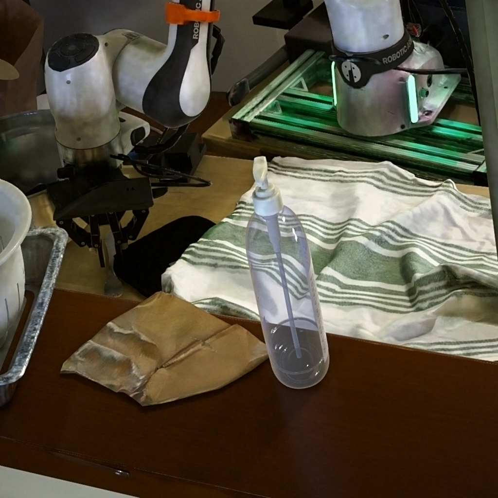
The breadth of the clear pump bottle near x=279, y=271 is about 0.07 metres.
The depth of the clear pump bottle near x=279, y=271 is 1.64 metres.
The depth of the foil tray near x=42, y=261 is 1.99 metres.
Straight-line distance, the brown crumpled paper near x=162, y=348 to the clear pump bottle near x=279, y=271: 0.26 metres.
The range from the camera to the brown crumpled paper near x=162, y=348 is 1.84 metres.
